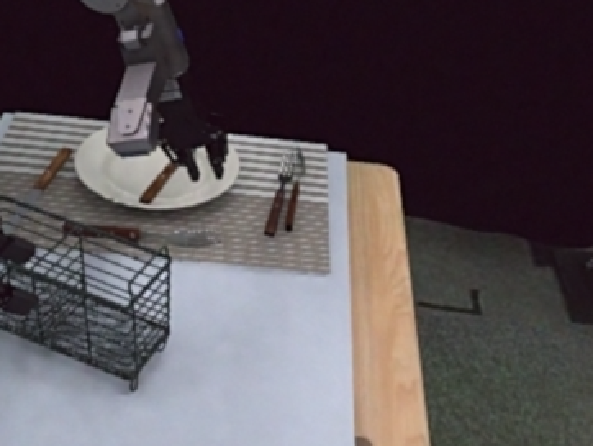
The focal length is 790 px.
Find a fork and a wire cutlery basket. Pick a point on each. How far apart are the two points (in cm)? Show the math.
Fork: at (271, 232), depth ≈ 101.7 cm
Wire cutlery basket: at (117, 307), depth ≈ 72.0 cm
Offset in the image plane ≈ 15.7 cm
Depth offset = 101.7 − 72.0 = 29.7 cm
Distance = √(offset in the image plane² + depth offset²) = √(15.7² + 29.7²) = 33.6 cm
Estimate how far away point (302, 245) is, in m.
1.021
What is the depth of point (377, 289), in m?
1.010
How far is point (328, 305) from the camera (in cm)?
94.7
